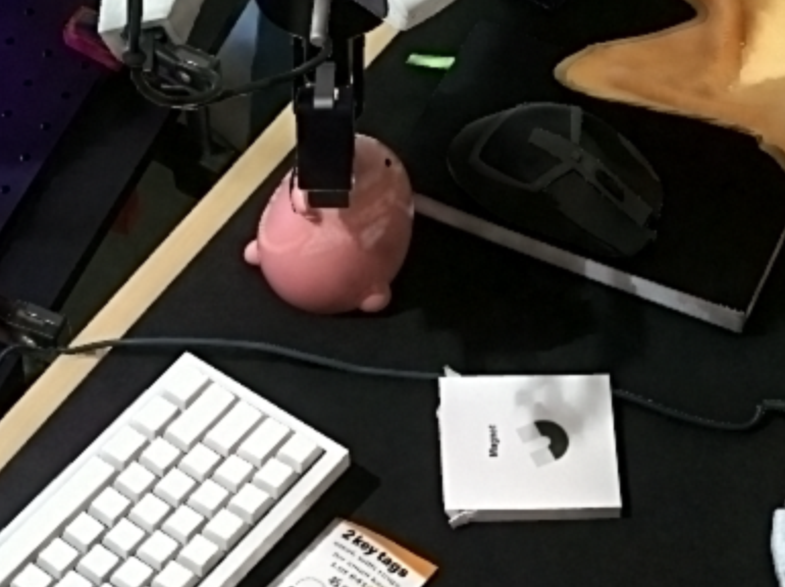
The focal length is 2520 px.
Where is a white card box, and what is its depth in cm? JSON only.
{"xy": [527, 431], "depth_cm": 134.7}
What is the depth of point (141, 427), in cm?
132.3
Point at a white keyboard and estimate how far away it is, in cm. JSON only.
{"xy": [170, 506], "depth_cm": 128.8}
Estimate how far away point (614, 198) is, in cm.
140.3
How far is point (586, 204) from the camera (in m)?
1.395
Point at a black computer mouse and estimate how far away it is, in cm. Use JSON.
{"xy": [549, 192], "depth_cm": 139.4}
